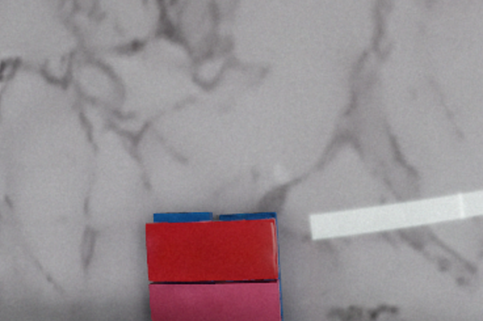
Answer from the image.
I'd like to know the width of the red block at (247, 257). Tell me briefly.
Around 19 mm, I'd say.
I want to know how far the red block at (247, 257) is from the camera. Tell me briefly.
It's roughly 154 mm from the lens.
